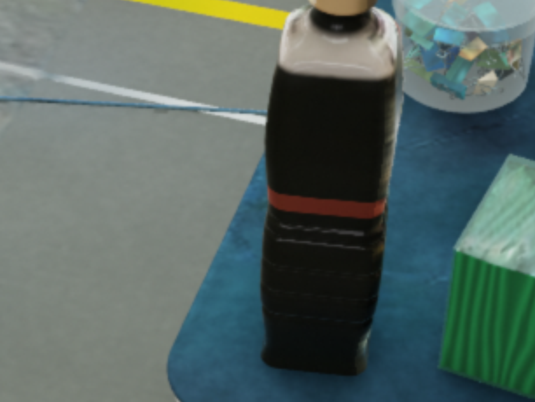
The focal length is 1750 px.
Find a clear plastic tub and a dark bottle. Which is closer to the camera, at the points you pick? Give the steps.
Clear plastic tub: pixel (504, 72), depth ≈ 117.7 cm
Dark bottle: pixel (312, 200), depth ≈ 93.5 cm
Compare the depths: 93.5 < 117.7
Closer to the camera: dark bottle
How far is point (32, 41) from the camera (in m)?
2.518
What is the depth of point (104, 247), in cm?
219.1
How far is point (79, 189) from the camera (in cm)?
227.4
